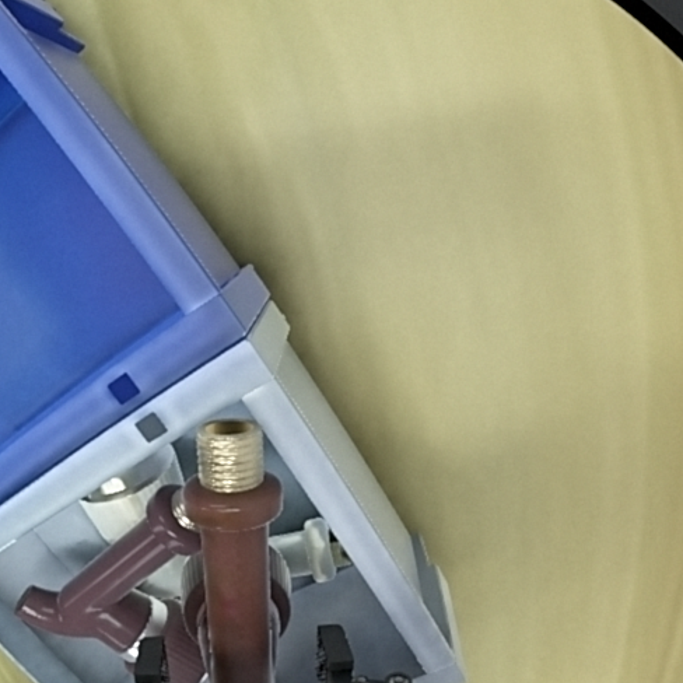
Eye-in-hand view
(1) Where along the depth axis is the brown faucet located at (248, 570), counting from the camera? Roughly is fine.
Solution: Somewhere near 5 inches.
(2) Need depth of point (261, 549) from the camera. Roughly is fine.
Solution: I'd estimate 5 inches.
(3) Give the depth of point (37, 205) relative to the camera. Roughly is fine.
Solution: 8 inches or so.
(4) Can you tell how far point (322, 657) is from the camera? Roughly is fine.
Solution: 6 inches, roughly.
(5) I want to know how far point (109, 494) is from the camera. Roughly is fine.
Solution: The depth is 7 inches.
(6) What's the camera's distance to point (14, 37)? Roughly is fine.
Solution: Roughly 4 inches.
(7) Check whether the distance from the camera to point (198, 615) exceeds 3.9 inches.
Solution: yep
